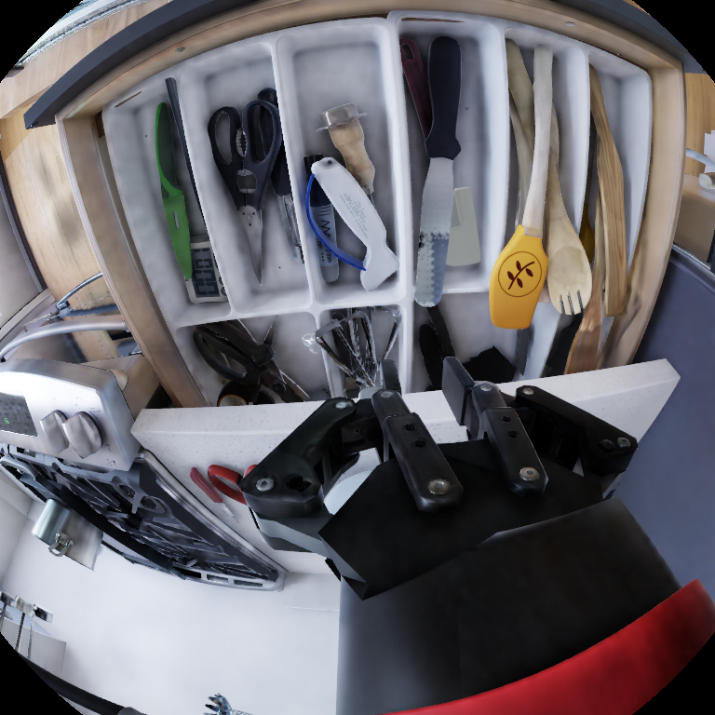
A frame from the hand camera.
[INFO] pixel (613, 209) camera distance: 230 millimetres
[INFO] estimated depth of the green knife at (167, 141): 223 millimetres
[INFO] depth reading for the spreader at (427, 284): 297 millimetres
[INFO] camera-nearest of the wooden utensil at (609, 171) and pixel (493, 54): pixel (493, 54)
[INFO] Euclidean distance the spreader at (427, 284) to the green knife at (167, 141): 314 millimetres
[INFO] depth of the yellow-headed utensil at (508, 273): 273 millimetres
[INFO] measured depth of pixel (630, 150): 196 millimetres
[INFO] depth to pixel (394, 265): 307 millimetres
